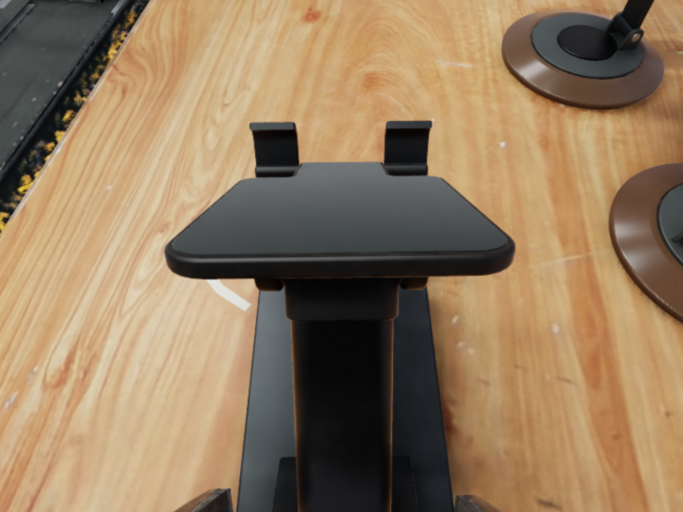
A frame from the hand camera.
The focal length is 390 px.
move needed by the fingertips to reach the round phone stand near [536, 43], gripper frame
=> Right: 0.117 meters; up: 0.117 meters; forward: 0.201 meters.
in gripper frame, up/down to the surface at [119, 87]?
=> Up: 0.094 meters.
distance left right from fingers to the surface at [422, 223]?
=> Right: 0.018 meters.
how much do we translate the arm in the plane normal to the approach direction to target the surface at [170, 323]
=> Left: 0.071 meters; up: 0.009 meters.
how far left or right do the fingers have to go to be in line with the surface at [119, 87]
=> Left: 0.133 meters.
Distance the end effector must still advance to draw even with the surface at [170, 323]?
=> 0.063 meters.
